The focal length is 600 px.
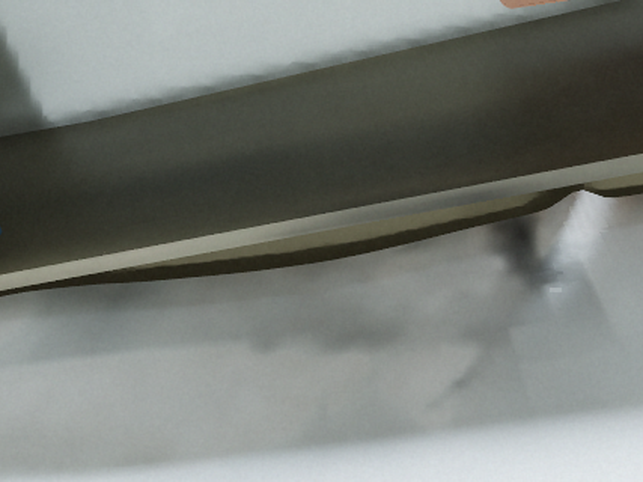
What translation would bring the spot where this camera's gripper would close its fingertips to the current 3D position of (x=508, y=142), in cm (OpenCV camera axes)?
(15.6, -7.2, 43.2)

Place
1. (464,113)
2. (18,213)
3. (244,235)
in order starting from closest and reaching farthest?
(244,235) < (464,113) < (18,213)

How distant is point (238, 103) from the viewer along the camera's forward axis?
2.430ft

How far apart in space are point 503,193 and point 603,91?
0.17 meters

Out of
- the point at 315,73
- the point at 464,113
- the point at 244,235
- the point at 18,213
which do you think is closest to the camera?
the point at 244,235

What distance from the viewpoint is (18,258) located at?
544mm

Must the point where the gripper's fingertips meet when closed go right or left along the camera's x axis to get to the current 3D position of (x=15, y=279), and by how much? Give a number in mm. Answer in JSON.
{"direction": "left", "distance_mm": 267}

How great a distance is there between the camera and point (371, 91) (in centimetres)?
66.9

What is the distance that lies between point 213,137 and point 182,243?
207 mm

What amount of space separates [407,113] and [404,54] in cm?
17.1

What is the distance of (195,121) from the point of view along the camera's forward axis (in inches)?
28.62

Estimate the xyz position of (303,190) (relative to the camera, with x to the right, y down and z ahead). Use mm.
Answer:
(-16, -44, 525)

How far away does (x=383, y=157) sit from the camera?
1.765 feet

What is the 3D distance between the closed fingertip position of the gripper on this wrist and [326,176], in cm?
46.4

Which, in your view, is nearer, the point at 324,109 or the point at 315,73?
the point at 324,109

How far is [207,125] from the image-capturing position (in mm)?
705

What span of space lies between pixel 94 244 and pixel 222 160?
0.512ft

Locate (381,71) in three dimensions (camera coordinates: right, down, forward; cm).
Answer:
(7.1, -20.0, 71.0)

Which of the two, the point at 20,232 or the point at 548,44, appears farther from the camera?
the point at 548,44

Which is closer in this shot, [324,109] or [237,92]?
[324,109]

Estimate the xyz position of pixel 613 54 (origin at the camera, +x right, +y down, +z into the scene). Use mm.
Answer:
(289, -184, 592)

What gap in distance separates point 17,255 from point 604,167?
50.1 centimetres

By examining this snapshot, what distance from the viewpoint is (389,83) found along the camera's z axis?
0.67 metres

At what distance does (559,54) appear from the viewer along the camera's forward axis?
2.048 feet

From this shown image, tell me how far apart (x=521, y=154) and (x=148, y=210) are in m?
0.34

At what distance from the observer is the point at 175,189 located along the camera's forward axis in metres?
0.59
